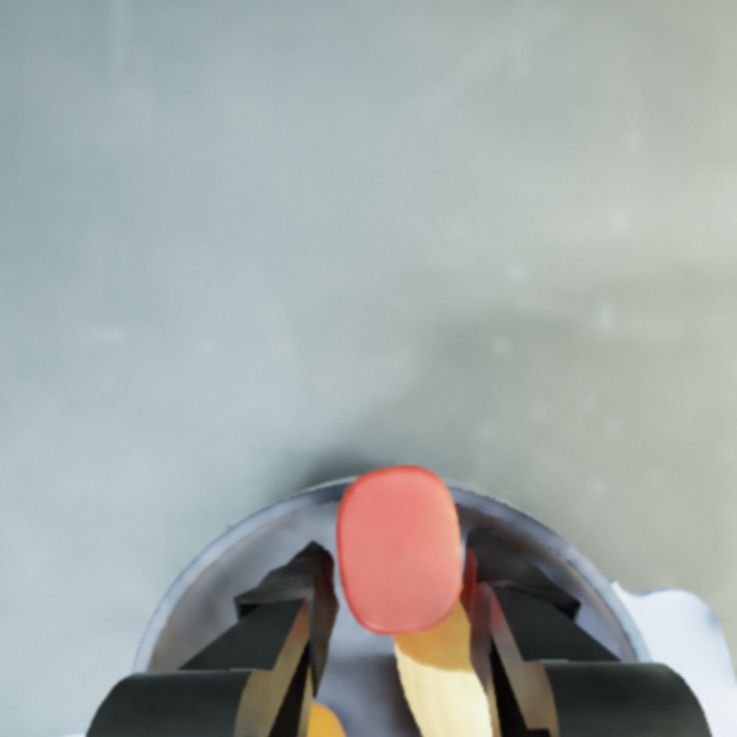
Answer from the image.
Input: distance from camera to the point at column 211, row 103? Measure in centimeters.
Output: 22.5 cm
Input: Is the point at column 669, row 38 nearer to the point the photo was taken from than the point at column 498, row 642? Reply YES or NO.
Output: NO
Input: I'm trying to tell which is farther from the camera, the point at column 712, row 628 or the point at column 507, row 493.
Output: The point at column 507, row 493
